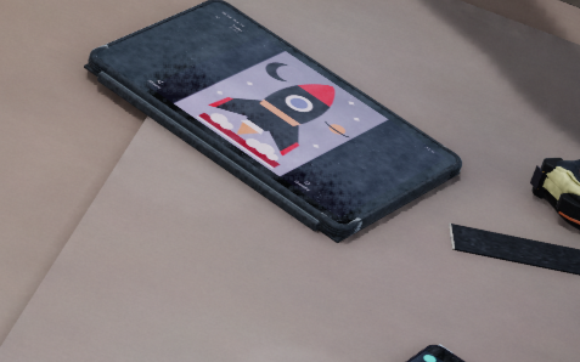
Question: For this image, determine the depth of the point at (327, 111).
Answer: 2.10 m

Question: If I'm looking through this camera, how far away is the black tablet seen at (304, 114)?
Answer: 2.08 m

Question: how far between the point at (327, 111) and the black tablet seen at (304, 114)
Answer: 0.02 m

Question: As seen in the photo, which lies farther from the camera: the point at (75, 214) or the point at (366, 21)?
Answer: the point at (366, 21)

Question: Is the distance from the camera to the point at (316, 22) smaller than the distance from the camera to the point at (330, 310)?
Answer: no

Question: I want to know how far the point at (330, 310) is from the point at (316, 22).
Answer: 0.39 m

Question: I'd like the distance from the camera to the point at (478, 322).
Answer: 1.95 m

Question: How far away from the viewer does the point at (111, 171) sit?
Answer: 1.99 m

